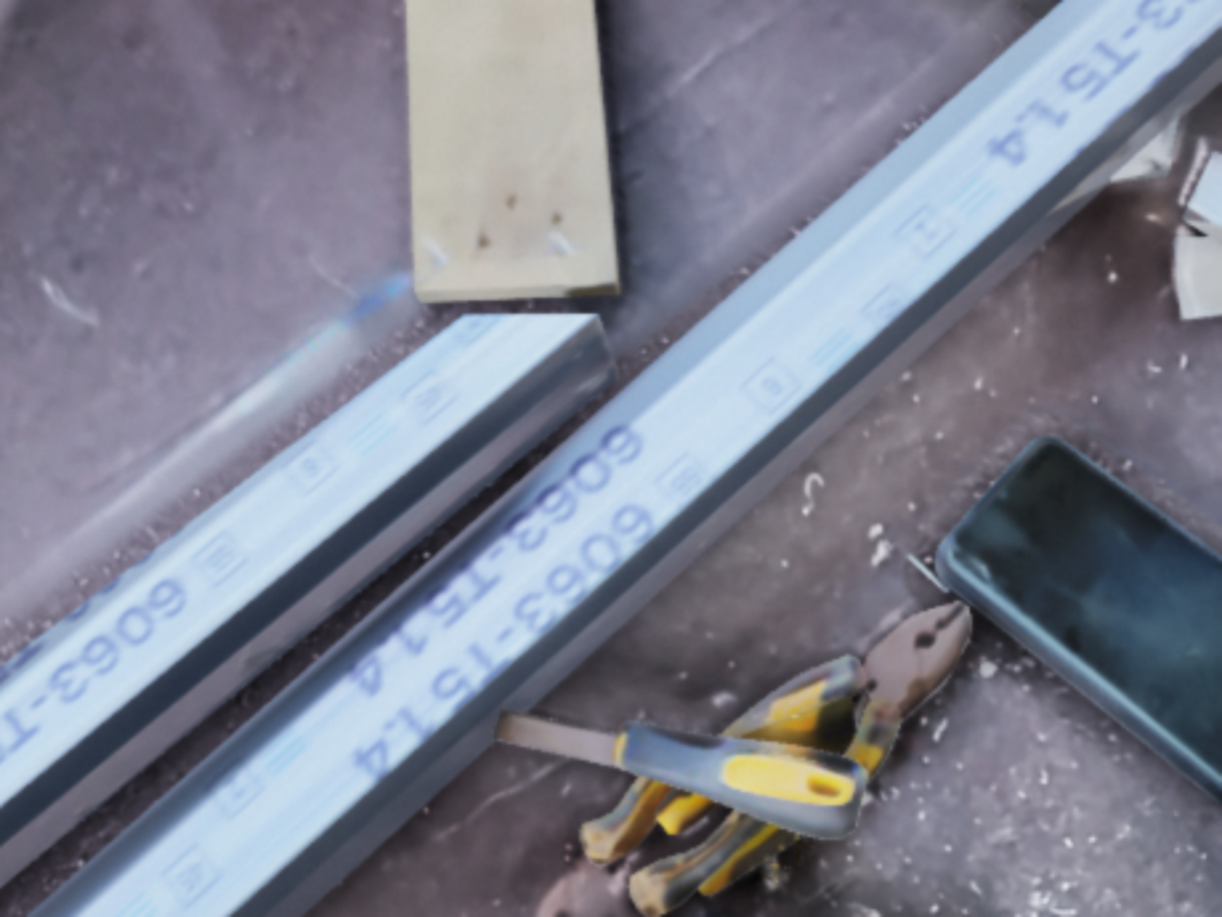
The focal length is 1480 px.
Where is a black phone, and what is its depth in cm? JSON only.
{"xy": [1053, 596], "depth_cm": 65.3}
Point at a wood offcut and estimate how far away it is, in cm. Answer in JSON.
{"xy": [498, 86], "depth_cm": 78.9}
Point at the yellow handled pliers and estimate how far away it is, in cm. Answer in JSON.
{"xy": [912, 657], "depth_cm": 65.8}
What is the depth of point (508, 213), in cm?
76.5
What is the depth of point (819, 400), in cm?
66.7
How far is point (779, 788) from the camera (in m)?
0.62
